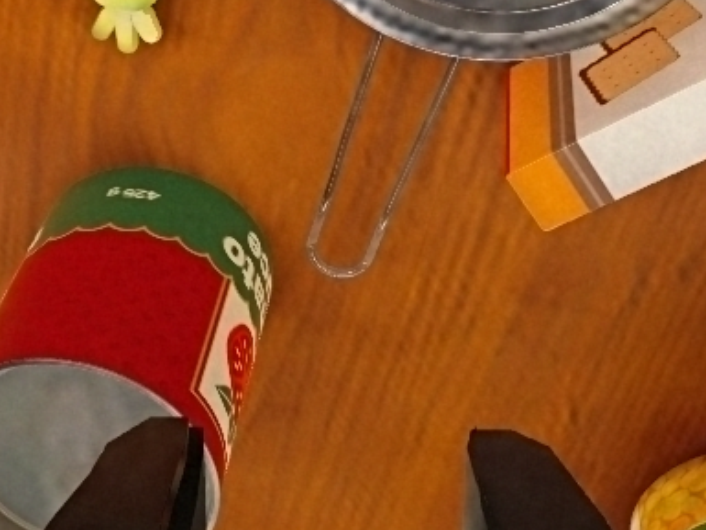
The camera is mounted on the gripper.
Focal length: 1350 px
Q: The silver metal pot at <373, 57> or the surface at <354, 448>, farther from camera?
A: The surface at <354, 448>
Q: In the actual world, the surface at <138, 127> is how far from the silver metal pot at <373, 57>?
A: About 3.1 in
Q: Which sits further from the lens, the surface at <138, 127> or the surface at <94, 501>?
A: The surface at <138, 127>
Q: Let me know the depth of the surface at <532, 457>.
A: About 7.4 in
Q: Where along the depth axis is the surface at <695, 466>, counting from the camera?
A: About 15.1 in
